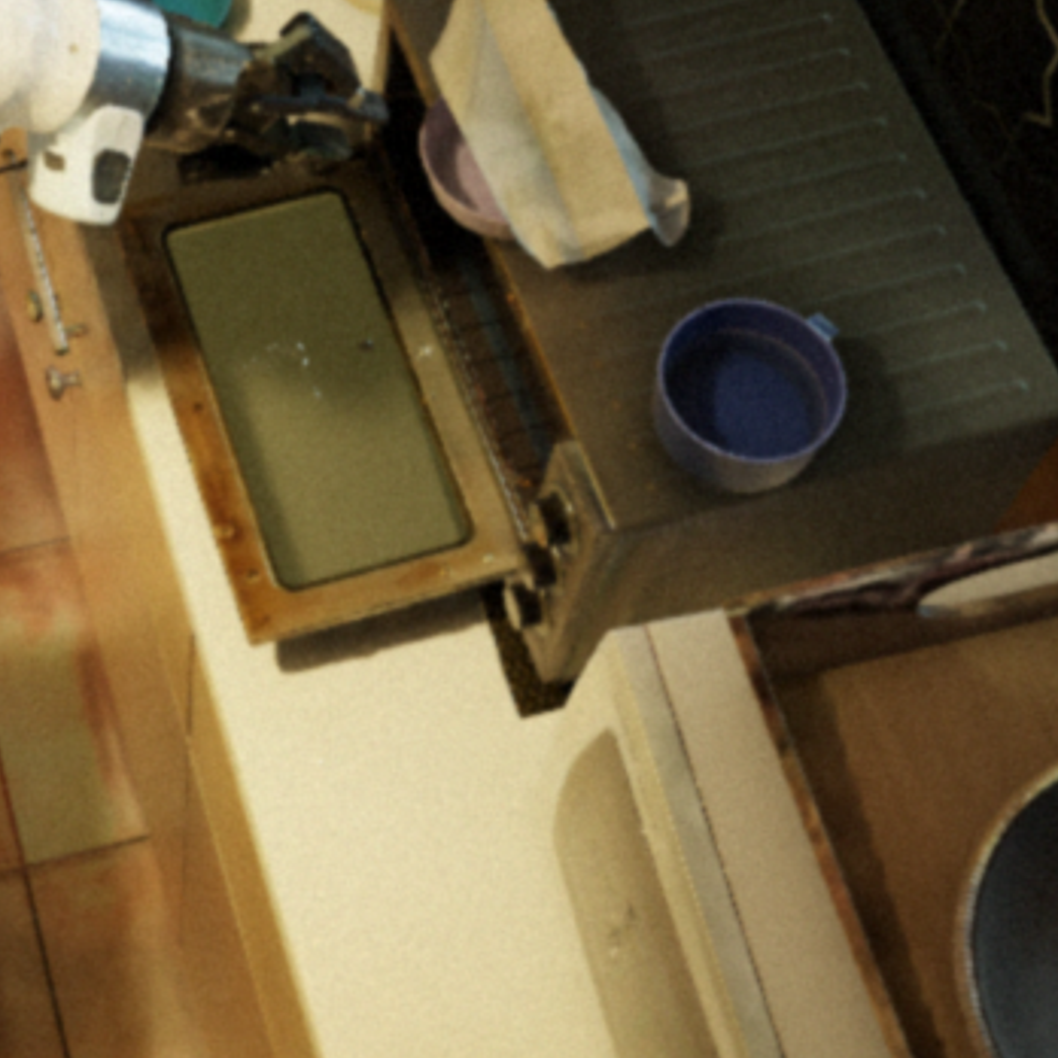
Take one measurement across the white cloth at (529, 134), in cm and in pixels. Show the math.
Actual size ≈ 8.3 cm
Opposite edges: (480, 167), (595, 90)
Size in the image = √((595 - 480)² + (167 - 90)²) = 138 px
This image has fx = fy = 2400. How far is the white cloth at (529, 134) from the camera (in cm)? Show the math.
Distance = focal length × actual size / size in the image = 2400 × 8.3 / 138 = 144.3 cm
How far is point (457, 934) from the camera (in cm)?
152.7
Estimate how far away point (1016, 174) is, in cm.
171.6
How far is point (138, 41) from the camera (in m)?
1.305
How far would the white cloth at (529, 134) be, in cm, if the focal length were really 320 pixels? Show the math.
Distance = focal length × actual size / size in the image = 320 × 8.3 / 138 = 19.2 cm
